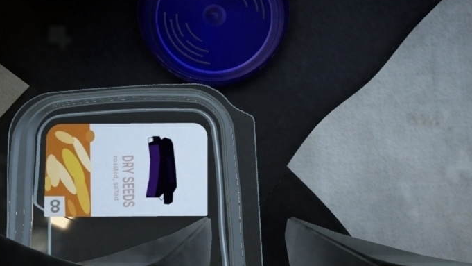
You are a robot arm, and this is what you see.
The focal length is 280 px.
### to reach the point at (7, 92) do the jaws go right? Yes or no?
No

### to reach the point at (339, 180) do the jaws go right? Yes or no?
Yes

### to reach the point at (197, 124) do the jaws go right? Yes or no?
No

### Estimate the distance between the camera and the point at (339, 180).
Approximately 6.1 inches.

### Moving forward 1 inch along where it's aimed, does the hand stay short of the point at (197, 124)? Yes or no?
Yes

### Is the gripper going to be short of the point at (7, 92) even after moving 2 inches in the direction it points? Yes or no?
Yes

